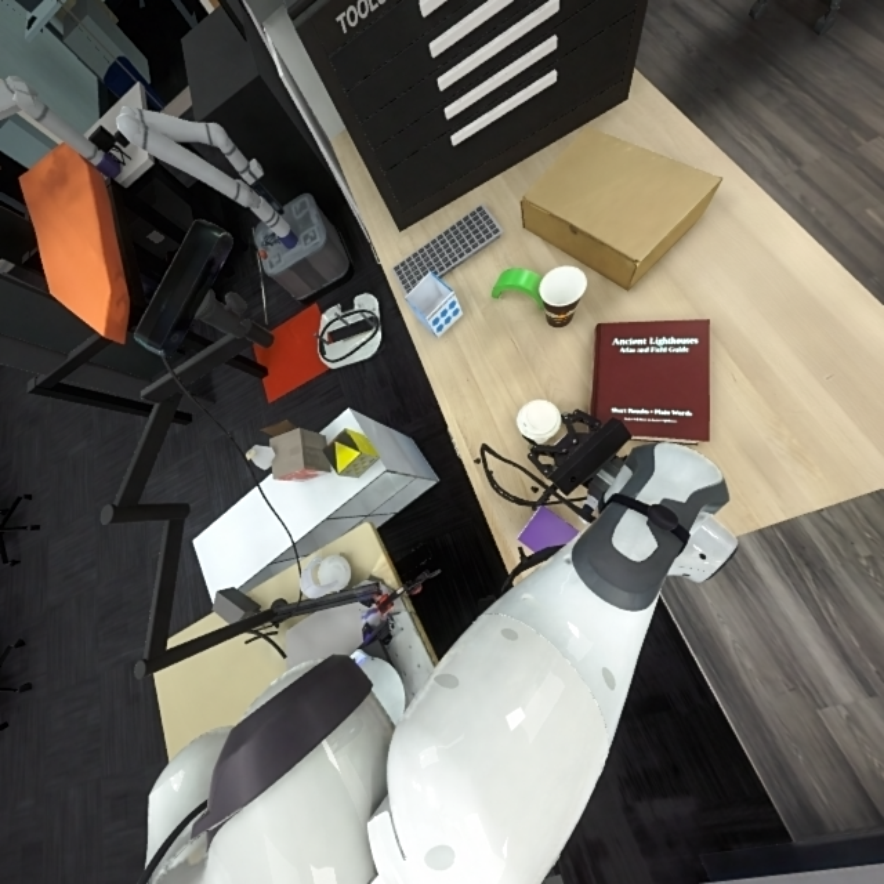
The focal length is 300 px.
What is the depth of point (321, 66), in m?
0.574
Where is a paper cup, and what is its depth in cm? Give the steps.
Position in the image: (567, 299)
Opposite edges: (540, 286), (578, 303)
Size in pixels = sqrt((578 - 540)^2 + (303 - 286)^2) = 42 px
Real size: about 9.1 cm
Distance from the camera = focal length * real size / size in pixels = 300 * 9.1 / 42 = 65.0 cm
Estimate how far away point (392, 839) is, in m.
0.158
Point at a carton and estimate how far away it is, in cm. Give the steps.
Position in the image: (300, 446)
Opposite edges: (281, 480), (302, 428)
Size in pixels = sqrt((302 - 281)^2 + (480 - 428)^2) = 56 px
Real size: about 19.8 cm
Distance from the camera = focal length * real size / size in pixels = 300 * 19.8 / 56 = 106.1 cm
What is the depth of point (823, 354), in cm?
55.6
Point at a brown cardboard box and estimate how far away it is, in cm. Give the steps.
Position in the image: (609, 198)
Opposite edges: (554, 161), (680, 237)
Size in pixels = sqrt((680 - 554)^2 + (237 - 161)^2) = 147 px
Real size: about 32.9 cm
Distance from the camera = focal length * real size / size in pixels = 300 * 32.9 / 147 = 67.1 cm
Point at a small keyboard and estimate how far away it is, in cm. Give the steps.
Position in the image: (462, 247)
Opposite edges: (399, 285), (494, 217)
Size in pixels = sqrt((494 - 399)^2 + (285 - 217)^2) = 117 px
Real size: about 30.2 cm
Distance from the camera = focal length * real size / size in pixels = 300 * 30.2 / 117 = 77.4 cm
